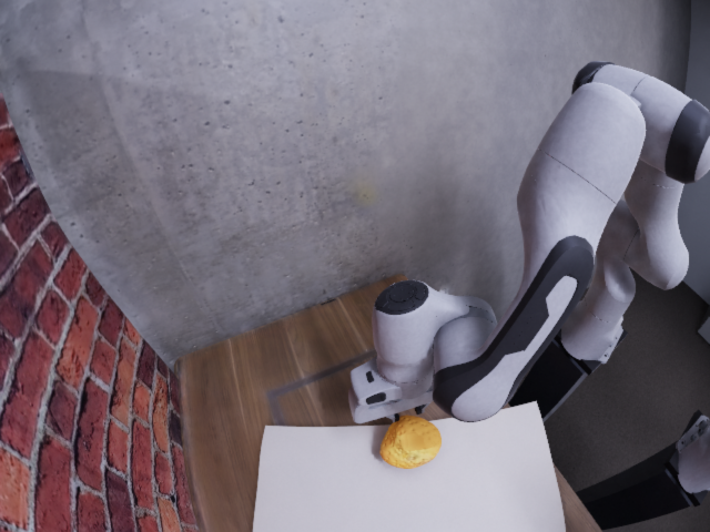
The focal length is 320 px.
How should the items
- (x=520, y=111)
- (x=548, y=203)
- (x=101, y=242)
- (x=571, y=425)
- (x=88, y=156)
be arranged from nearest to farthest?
1. (x=548, y=203)
2. (x=88, y=156)
3. (x=101, y=242)
4. (x=520, y=111)
5. (x=571, y=425)

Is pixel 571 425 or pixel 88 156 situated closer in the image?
pixel 88 156

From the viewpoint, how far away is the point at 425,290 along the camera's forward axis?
0.397 m

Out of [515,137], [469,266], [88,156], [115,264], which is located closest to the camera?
[88,156]

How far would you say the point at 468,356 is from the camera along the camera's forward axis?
0.327m

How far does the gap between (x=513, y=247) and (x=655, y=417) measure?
142.6cm

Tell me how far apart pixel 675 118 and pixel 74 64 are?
904 mm

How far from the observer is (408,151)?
746 millimetres

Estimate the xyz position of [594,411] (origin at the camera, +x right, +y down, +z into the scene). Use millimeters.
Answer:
(1282, 782, 1238)

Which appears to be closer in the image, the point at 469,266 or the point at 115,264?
the point at 115,264

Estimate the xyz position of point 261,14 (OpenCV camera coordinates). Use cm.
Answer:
(-17.6, -47.3, 44.9)

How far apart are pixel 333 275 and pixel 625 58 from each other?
155.0cm

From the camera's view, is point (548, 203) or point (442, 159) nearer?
point (548, 203)

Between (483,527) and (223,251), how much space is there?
814 millimetres

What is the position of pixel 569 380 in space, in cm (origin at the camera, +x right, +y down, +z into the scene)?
(57.4, 30.7, 67.7)

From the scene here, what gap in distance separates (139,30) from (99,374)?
2.069ft

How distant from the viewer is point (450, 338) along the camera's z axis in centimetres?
37.2

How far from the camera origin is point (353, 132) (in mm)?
667

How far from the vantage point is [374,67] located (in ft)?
1.942

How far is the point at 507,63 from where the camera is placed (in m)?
0.685

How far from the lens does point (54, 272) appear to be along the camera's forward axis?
38.3 cm

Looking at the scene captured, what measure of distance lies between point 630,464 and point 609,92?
5.971ft

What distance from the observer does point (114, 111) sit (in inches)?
17.18
